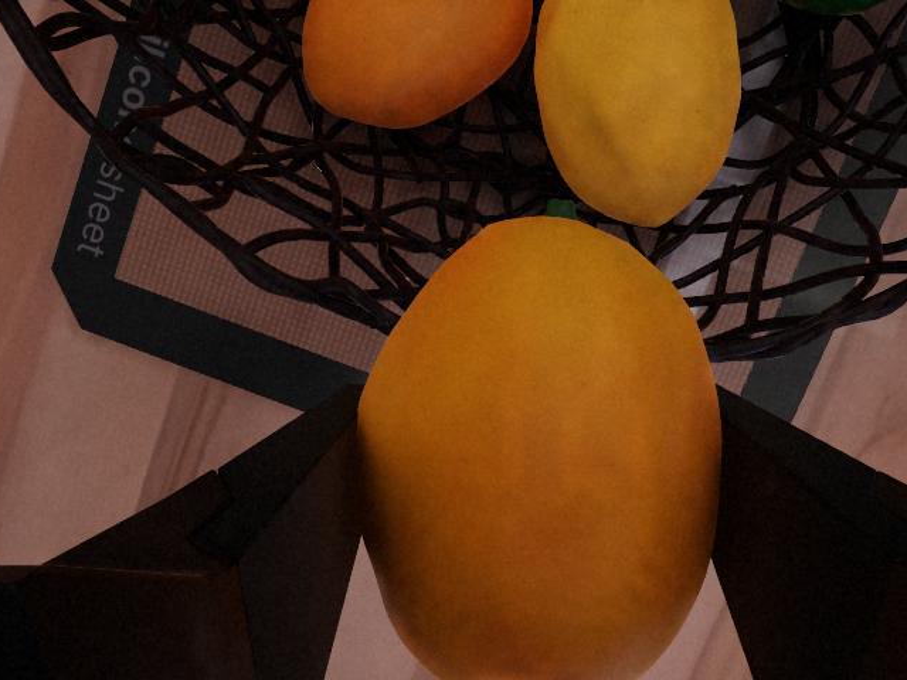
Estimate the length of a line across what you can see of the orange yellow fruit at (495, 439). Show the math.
Physical size ≈ 4.6 cm
Opposite edges: (356, 439), (721, 439)
Size in pixels = 721 - 356 = 365 px
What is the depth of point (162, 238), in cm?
27.5
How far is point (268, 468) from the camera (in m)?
0.075
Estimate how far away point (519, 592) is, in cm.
7.6
